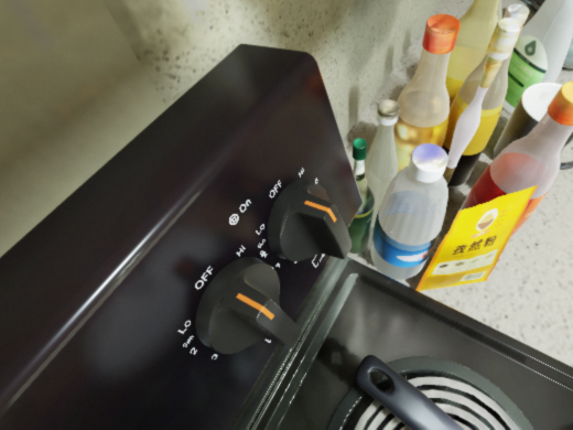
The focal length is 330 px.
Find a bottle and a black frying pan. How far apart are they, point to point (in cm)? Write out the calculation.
Bottle: pixel (505, 35), depth ~ 29.4 cm
Black frying pan: pixel (401, 396), depth ~ 27.1 cm
Offset in the image plane ~ 32.4 cm
Depth offset = 29.4 - 27.1 = 2.3 cm
Total distance = sqrt(offset in the image plane**2 + depth offset**2) = sqrt(32.4**2 + 2.3**2) = 32.5 cm
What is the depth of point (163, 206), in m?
0.14
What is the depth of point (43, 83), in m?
0.17
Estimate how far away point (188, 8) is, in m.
0.23
